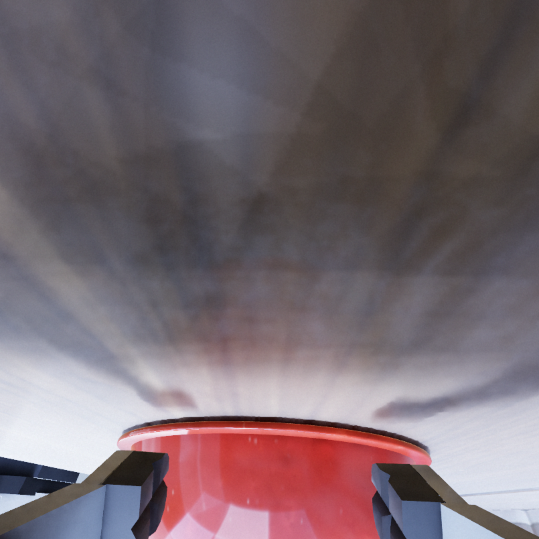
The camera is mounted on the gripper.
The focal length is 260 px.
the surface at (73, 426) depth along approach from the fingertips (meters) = 0.04
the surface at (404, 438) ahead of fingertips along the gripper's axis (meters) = 0.03
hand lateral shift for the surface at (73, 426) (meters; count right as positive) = -0.09
